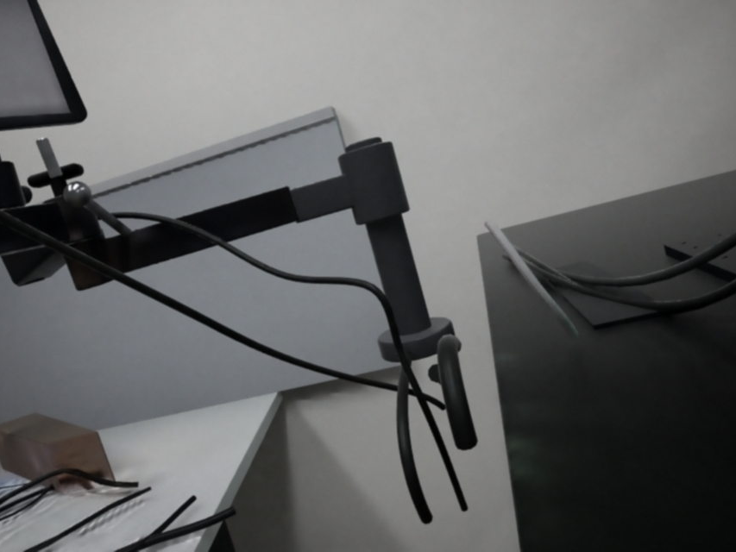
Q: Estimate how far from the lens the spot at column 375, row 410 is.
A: I'd estimate 1276 mm.
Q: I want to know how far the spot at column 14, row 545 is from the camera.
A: 837 mm from the camera.
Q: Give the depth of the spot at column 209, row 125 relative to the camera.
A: Looks like 1215 mm.
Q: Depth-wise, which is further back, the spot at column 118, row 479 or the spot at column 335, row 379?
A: The spot at column 335, row 379 is further.
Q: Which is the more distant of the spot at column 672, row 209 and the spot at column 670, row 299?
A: I'd go with the spot at column 672, row 209.
